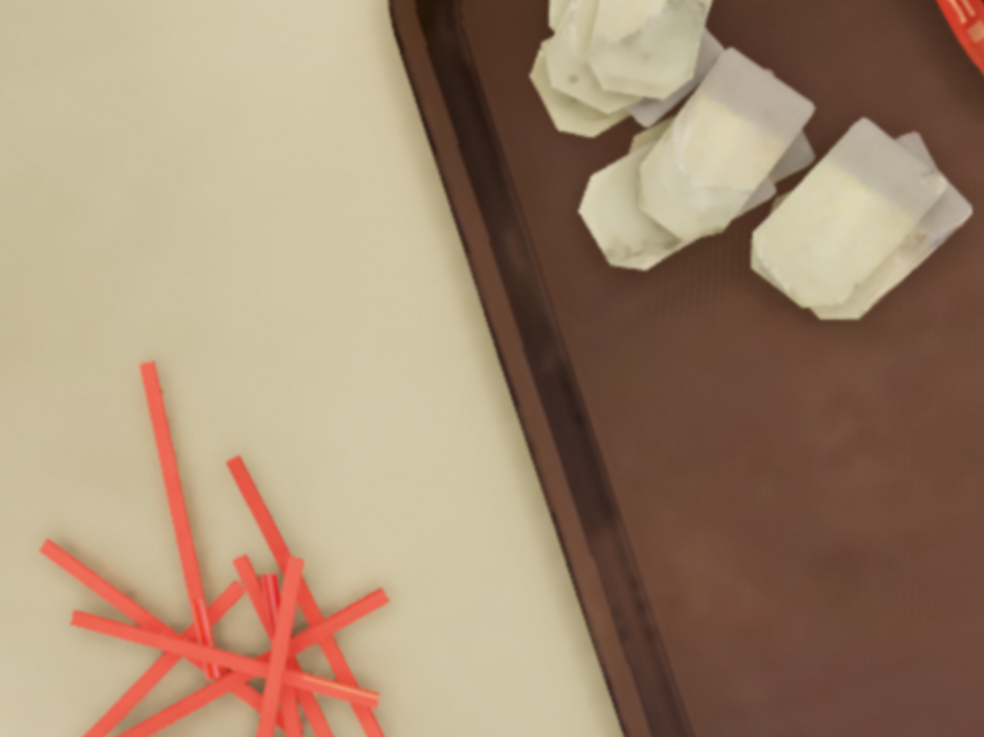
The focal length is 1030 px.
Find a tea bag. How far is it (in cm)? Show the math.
Pixel: (849, 193)
Edge pixels: (778, 288), (907, 151)
Span in pixels = sqrt((907 - 778)^2 + (288 - 151)^2) = 188 px
Actual span: about 6.1 cm
Depth = focal length * actual span / span in pixels = 1030 * 6.1 / 188 = 33.4 cm
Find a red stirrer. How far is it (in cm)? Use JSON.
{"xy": [261, 736], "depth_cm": 40.6}
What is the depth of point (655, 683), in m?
0.380
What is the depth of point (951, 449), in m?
0.365
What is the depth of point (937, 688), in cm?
37.1
